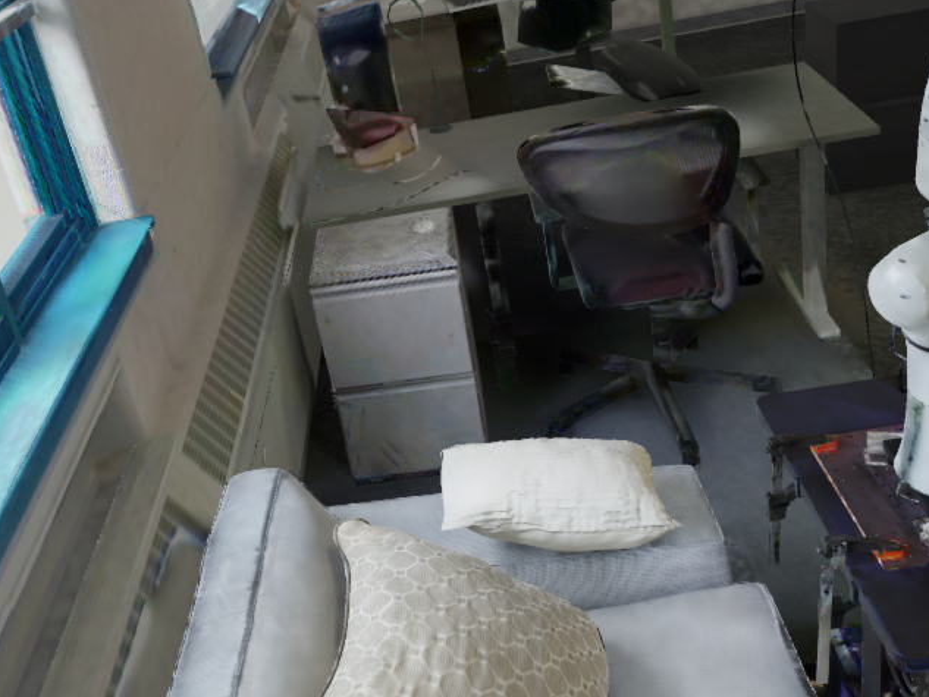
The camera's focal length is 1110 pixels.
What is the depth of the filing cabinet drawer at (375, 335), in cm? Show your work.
Physical size ~ 37.8 cm
Endpoints: (324, 344), (467, 319)
Size in pixels = sqrt((467 - 324)**2 + (344 - 319)**2) = 145 px
Depth = focal length * physical size / size in pixels = 1110 * 37.8 / 145 = 289.4 cm
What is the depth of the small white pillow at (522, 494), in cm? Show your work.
Physical size ~ 37.9 cm
Endpoints: (443, 494), (655, 494)
Size in pixels = 655 - 443 = 212 px
Depth = focal length * physical size / size in pixels = 1110 * 37.9 / 212 = 198.4 cm
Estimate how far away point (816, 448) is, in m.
1.736
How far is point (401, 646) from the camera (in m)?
1.516
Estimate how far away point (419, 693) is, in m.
1.463
